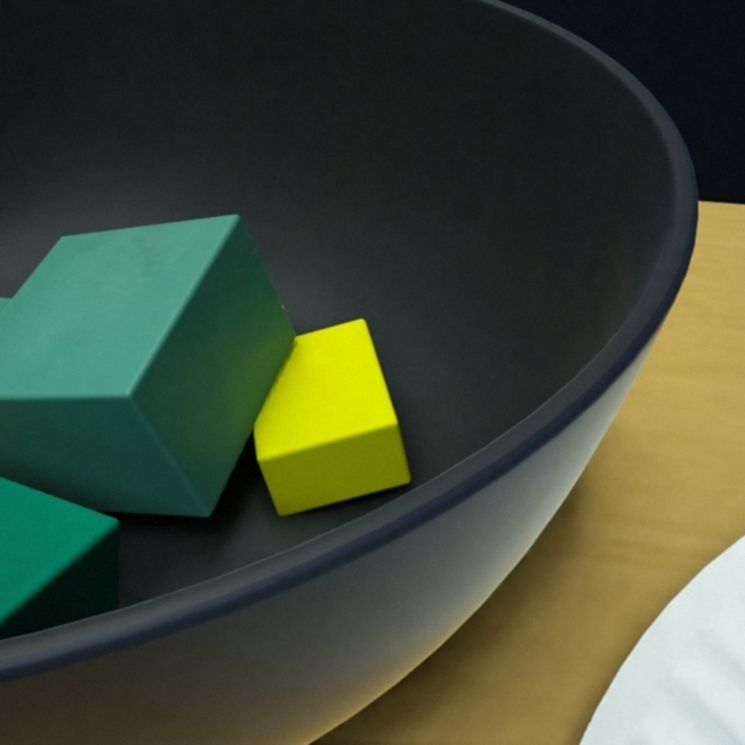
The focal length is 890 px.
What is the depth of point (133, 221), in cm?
19.7
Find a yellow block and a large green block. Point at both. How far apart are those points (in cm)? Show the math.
Yellow block: pixel (315, 399), depth ≈ 13.9 cm
Large green block: pixel (110, 339), depth ≈ 12.2 cm
Difference in the image plane ≈ 3.0 cm
Depth difference = 13.9 − 12.2 = 1.7 cm
Total distance = √(difference in the image plane² + depth difference²) = √(3.0² + 1.7²) = 3.4 cm
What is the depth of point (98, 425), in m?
0.118
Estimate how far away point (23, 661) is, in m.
0.049
